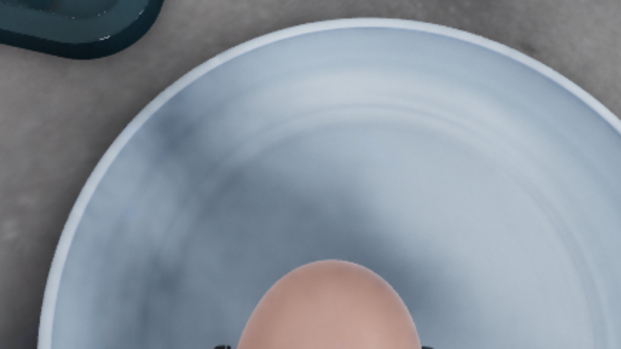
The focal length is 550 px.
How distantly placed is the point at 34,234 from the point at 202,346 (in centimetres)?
7.1

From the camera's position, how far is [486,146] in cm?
20.2

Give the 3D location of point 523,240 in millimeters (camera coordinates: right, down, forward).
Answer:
(72, 22, 194)

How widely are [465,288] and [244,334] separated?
0.092 meters

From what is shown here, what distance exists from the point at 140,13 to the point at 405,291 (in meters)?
0.140

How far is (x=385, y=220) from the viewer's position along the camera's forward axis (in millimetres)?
193

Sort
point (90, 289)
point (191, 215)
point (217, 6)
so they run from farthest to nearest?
1. point (217, 6)
2. point (191, 215)
3. point (90, 289)

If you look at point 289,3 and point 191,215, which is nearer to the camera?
point 191,215

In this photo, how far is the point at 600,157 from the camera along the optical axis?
189 millimetres

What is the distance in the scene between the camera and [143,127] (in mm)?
173

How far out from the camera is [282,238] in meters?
0.189

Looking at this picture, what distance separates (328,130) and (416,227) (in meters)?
0.046

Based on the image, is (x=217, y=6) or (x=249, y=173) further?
(x=217, y=6)

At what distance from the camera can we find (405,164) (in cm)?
19.9

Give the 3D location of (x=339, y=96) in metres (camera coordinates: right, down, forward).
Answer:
(0.011, -0.029, 0.202)

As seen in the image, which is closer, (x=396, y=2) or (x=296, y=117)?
(x=296, y=117)

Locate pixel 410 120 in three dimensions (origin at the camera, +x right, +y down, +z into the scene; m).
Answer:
(0.037, -0.020, 0.204)

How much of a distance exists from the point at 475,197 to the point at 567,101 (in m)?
0.044

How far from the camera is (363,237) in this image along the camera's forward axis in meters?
0.190

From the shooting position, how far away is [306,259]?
187 millimetres

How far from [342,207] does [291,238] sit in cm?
2.1

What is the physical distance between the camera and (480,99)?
20.0 cm

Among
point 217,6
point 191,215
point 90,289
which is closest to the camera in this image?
point 90,289
